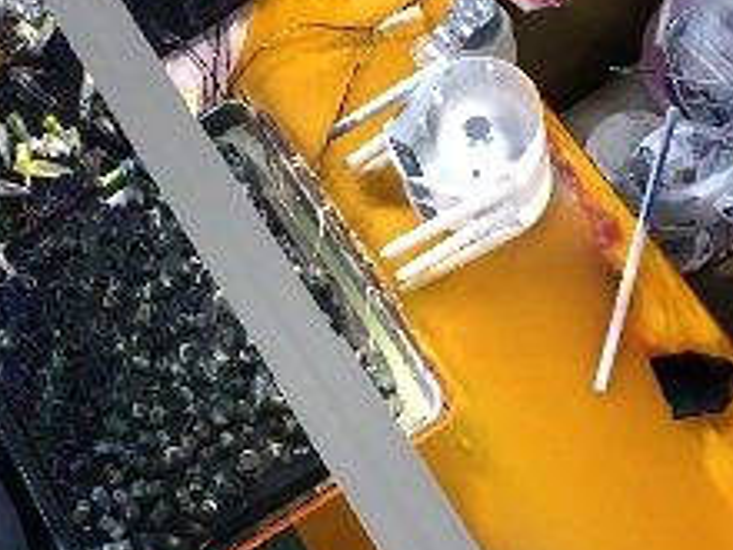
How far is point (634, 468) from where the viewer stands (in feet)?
4.953

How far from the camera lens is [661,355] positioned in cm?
153.9

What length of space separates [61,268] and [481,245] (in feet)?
1.394

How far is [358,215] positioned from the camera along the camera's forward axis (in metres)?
1.634

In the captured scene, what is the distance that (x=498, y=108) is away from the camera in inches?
58.45

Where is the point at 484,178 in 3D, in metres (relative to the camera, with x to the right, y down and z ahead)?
(0.106, -0.088, 1.436)

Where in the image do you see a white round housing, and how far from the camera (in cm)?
(438, 98), 149.3 cm

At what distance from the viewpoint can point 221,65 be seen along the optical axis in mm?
1662

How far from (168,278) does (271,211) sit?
0.404ft

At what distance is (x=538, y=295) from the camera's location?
5.173 ft

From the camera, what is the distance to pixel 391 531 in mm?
800

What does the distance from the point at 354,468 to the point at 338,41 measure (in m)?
0.956

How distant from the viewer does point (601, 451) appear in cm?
151.9

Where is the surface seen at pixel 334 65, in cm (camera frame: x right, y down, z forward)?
(-3.5, -22.8, 169.3)
